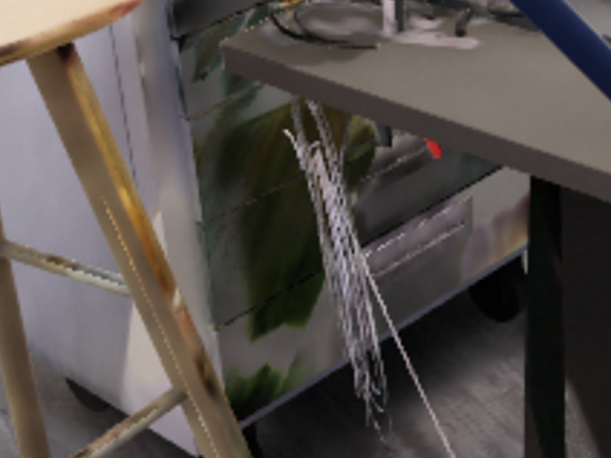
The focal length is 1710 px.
(1) Using depth, how far is point [53, 315] from point [220, 7]? Round it.
Solution: Around 0.5 m
(2) Using depth, how far is point [329, 349] from point [105, 148]? Round it.
Solution: Around 0.6 m
(3) Using depth, how far is point [96, 229] from point [260, 249]? Round it.
Solution: Around 0.2 m
(4) Give the depth of point [162, 286] relative to the camera. Round it.
Solution: Around 1.6 m
(5) Which has the larger depth value, point [220, 7] or point [329, 349]?
Solution: Point [329, 349]
(6) I'm trying to tell which is farther from the camera, point [105, 148] or point [260, 249].
Solution: Point [260, 249]
(7) Give the depth of point [96, 229] relative to the camera. Round it.
Solution: Around 1.9 m
(8) I need to know: is point [53, 315] over 0.9 m from the camera? Write 1 for yes and 0 for no.
Solution: 1
